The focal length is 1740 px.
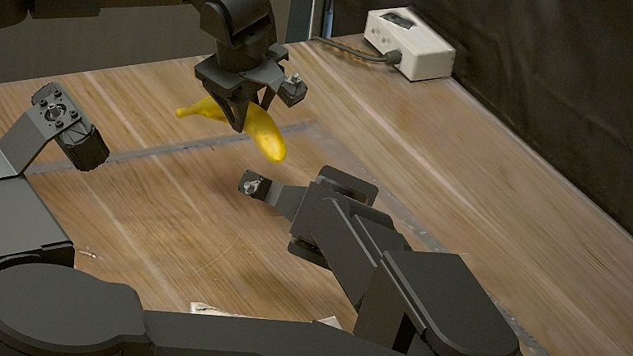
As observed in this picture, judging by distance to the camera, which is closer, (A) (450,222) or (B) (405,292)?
(B) (405,292)

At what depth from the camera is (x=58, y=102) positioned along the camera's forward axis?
1.517 meters

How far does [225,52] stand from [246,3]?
2.88 inches

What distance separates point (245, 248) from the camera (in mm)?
2108

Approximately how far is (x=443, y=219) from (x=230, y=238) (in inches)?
11.26

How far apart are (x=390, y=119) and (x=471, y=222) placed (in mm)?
260

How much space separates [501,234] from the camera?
7.252 ft

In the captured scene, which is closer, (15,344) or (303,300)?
(15,344)

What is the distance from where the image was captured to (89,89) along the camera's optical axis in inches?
93.75

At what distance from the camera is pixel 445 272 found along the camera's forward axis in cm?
156.4

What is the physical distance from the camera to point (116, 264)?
2044mm

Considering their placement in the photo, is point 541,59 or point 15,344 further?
point 541,59

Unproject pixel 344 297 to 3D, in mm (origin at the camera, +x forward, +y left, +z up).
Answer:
(2049, -33, -141)

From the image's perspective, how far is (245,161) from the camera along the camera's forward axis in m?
2.276

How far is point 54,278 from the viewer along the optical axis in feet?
4.550

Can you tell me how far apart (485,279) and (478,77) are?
519mm

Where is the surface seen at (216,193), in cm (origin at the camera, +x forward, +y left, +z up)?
(220.3, 12.7, -1.9)
